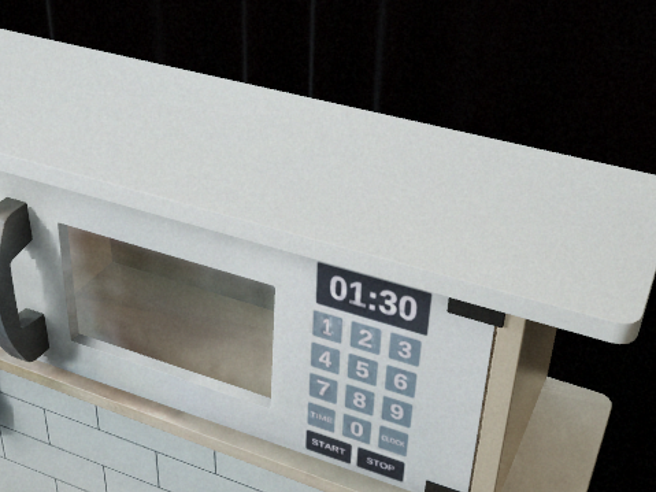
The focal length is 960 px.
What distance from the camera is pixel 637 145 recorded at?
119.3 cm

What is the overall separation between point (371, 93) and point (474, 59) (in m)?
0.178

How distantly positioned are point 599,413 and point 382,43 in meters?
0.850

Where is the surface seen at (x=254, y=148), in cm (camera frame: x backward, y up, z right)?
(-46.5, 4.7, -3.6)

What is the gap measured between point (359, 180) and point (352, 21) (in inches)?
35.49

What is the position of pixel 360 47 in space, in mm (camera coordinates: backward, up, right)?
(-1329, 276, 46)

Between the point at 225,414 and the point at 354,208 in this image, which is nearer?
the point at 354,208

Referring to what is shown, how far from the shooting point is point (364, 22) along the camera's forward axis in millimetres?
1311

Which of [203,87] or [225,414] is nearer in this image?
[225,414]

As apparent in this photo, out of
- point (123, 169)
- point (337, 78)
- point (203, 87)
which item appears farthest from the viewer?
point (337, 78)

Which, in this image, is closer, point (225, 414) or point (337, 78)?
point (225, 414)

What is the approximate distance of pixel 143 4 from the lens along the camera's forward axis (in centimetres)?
143.3

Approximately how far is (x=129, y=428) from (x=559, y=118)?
789 millimetres

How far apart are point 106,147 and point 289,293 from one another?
11.6cm

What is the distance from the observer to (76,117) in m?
0.487

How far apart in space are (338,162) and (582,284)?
13.5 cm

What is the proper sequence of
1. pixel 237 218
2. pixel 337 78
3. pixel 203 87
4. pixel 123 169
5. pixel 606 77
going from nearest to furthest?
pixel 237 218 → pixel 123 169 → pixel 203 87 → pixel 606 77 → pixel 337 78

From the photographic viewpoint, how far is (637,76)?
116.2 centimetres

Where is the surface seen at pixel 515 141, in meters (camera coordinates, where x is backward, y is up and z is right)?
(-1.274, 0.139, 0.250)

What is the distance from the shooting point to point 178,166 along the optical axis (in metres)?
0.448

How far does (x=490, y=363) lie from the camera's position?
1.347 ft

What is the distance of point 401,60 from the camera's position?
4.162ft

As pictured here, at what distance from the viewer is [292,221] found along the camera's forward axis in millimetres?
410
